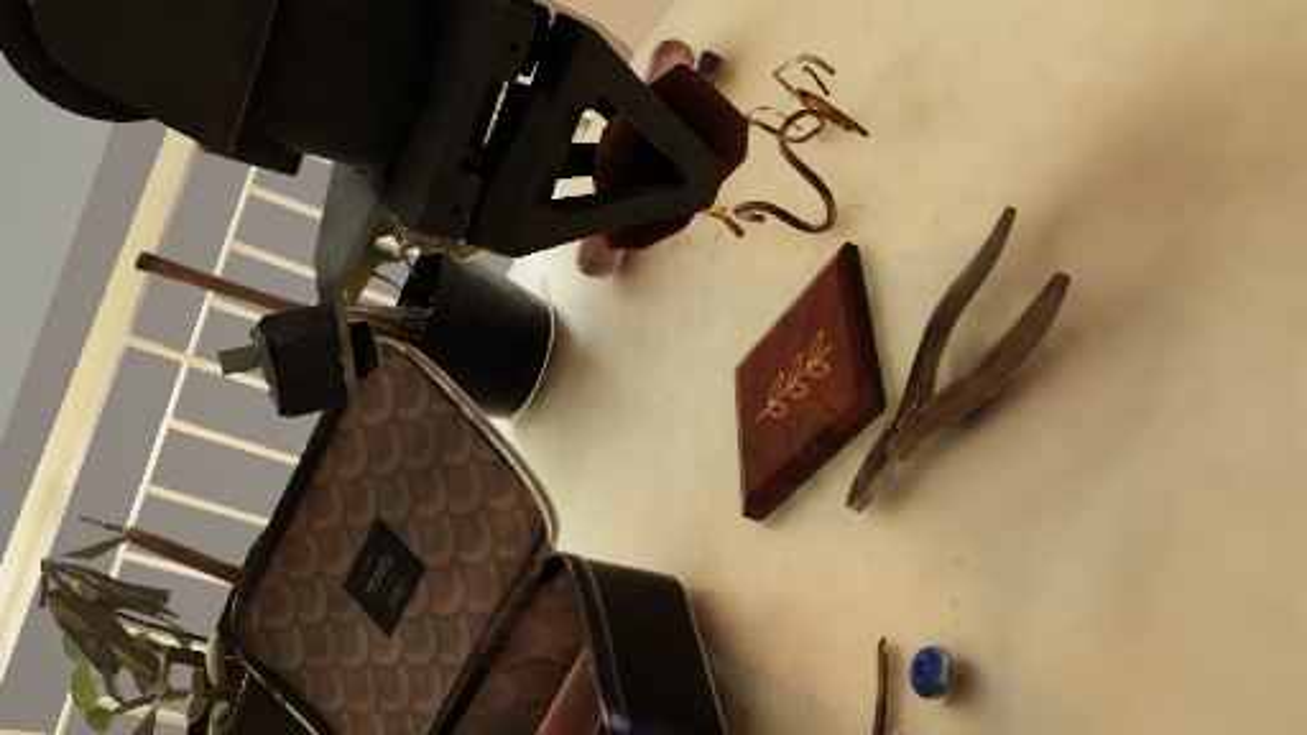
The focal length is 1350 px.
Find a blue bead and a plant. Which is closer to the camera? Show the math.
Blue bead: pixel (925, 667), depth ≈ 35.3 cm
Plant: pixel (100, 636), depth ≈ 64.5 cm
Comparison: 35.3 < 64.5
Closer: blue bead
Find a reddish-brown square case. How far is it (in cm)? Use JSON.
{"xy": [792, 399], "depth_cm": 46.6}
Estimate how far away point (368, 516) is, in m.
0.57
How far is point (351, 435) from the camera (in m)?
0.57
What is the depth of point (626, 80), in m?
0.38
